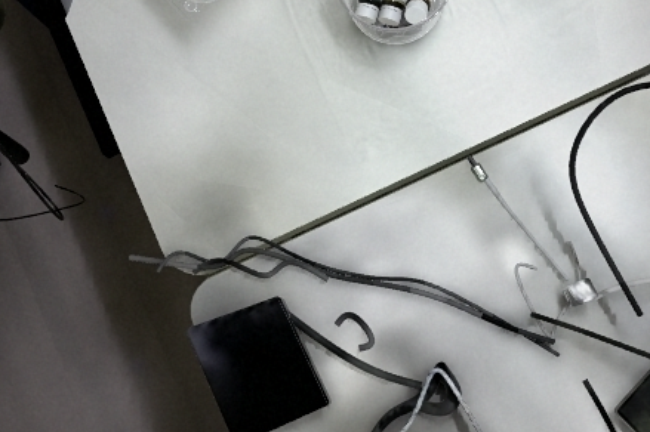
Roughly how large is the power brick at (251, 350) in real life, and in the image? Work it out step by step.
True span ≈ 11.7 cm
Edges: (234, 310), (284, 425)
Span in pixels = √((284 - 234)² + (425 - 310)²) = 125 px
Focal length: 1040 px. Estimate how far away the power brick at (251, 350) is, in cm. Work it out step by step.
Depth = focal length · true span / span in pixels = 1040 · 11.7 / 125 = 97.3 cm
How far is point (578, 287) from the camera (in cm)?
94.5
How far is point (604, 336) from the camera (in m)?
0.94
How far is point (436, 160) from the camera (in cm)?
102.9
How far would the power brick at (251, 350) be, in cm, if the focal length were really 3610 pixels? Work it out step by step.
Depth = focal length · true span / span in pixels = 3610 · 11.7 / 125 = 337.9 cm
